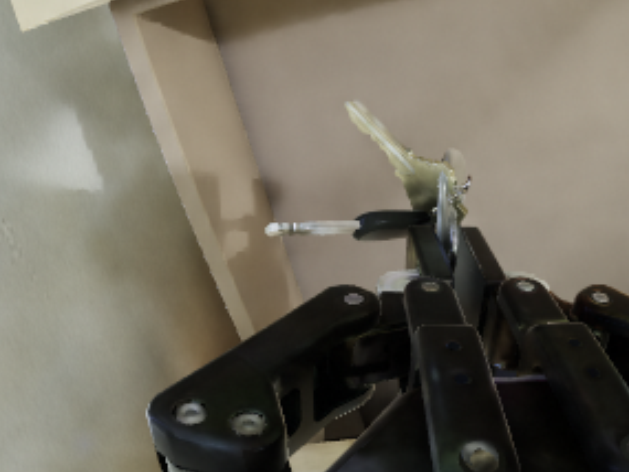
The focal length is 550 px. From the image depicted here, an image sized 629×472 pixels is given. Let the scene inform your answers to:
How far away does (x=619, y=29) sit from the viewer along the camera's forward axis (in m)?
0.25

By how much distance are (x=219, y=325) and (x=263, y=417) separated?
487 millimetres

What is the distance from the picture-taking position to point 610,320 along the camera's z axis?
11.0 cm

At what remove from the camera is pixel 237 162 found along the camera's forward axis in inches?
10.53

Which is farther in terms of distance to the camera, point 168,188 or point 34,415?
point 168,188

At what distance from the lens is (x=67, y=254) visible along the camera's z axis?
0.33 m

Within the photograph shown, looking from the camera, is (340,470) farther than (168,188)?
No

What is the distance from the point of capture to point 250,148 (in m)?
0.30

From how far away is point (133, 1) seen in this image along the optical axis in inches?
6.76

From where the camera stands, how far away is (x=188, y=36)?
0.23 m

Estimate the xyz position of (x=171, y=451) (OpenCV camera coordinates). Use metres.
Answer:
(-0.023, 0.035, 0.083)

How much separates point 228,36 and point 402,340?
0.20m

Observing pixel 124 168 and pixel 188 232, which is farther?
pixel 188 232

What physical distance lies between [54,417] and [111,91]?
26.4cm

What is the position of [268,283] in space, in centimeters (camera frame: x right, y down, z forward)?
(-2.4, 2.4, 27.9)

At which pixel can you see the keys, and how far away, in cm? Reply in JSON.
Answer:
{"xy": [442, 204], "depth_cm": 15.4}

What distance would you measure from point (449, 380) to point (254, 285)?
0.582ft

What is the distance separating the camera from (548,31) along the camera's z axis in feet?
0.83
